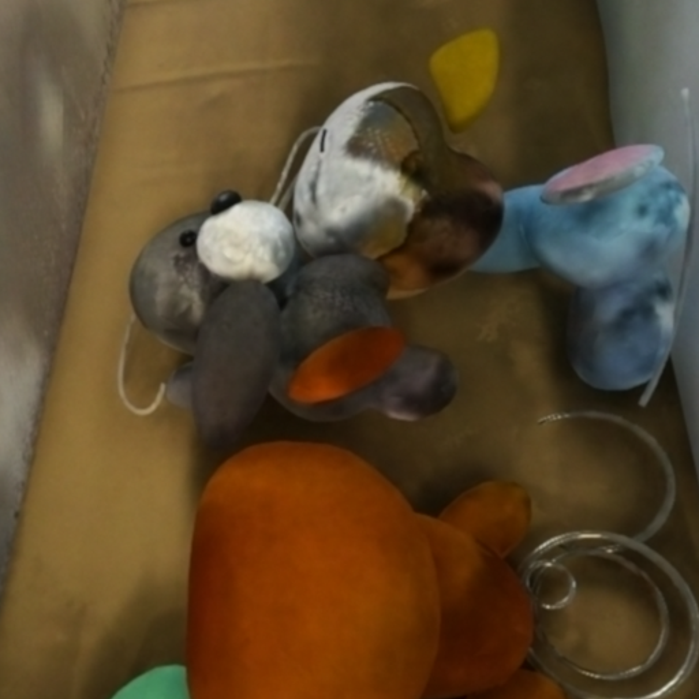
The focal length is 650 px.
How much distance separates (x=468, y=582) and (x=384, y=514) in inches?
1.33

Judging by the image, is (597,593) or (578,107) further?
(578,107)

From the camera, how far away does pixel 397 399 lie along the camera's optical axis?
135 mm

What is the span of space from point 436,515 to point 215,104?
141 millimetres

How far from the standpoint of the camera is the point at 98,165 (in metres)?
0.197

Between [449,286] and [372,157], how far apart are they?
0.169ft

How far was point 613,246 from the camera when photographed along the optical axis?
15.5cm

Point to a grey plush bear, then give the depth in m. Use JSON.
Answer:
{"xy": [213, 258], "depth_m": 0.130}

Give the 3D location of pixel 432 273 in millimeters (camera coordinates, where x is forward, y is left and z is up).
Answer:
(157, -17, 16)

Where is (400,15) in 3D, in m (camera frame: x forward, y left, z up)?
(0.235, -0.013, 0.104)

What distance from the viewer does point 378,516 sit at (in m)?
0.091

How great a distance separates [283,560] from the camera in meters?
0.085

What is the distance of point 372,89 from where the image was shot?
153 mm

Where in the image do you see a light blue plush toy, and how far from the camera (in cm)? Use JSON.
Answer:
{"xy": [587, 225], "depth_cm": 15.4}

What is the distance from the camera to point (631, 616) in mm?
142

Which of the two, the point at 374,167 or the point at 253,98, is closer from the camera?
the point at 374,167

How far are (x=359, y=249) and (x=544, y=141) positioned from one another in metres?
0.098

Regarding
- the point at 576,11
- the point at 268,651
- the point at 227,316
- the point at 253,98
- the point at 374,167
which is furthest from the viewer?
the point at 576,11

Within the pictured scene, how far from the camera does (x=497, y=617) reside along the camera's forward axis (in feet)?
0.376

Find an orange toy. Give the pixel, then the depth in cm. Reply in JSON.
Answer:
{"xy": [406, 591], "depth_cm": 8.7}
